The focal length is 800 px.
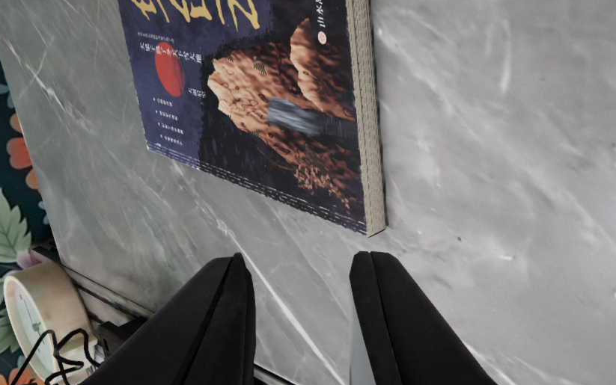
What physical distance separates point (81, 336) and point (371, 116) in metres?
0.51

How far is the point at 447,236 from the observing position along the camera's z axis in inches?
13.92

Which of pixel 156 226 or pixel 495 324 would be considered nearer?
pixel 495 324

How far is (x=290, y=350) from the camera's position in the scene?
0.50 metres

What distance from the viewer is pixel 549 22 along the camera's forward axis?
277mm

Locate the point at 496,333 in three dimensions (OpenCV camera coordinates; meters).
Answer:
(0.083, 0.062, 0.349)

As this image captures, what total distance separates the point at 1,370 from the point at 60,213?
8.82 inches

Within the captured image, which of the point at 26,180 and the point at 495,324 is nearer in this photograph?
the point at 495,324

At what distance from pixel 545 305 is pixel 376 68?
0.12 m

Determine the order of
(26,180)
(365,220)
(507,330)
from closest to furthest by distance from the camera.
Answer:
(507,330) < (365,220) < (26,180)

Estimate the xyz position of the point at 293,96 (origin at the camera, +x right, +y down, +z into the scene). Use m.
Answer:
(-0.007, -0.046, 0.384)

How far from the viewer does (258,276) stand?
0.50m

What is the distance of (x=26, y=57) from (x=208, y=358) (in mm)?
674

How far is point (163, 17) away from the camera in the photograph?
455 millimetres

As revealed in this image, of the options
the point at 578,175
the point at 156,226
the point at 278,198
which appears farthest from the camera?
the point at 156,226

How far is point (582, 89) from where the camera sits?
10.84 inches

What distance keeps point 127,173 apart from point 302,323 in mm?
202

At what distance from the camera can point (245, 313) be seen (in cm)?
7.6

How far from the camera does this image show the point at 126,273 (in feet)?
2.20

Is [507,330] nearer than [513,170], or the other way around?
[513,170]

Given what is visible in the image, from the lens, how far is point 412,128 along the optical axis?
13.71 inches

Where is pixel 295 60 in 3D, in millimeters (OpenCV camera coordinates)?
(-6, -61, 373)

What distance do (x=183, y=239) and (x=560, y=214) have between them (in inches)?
12.64
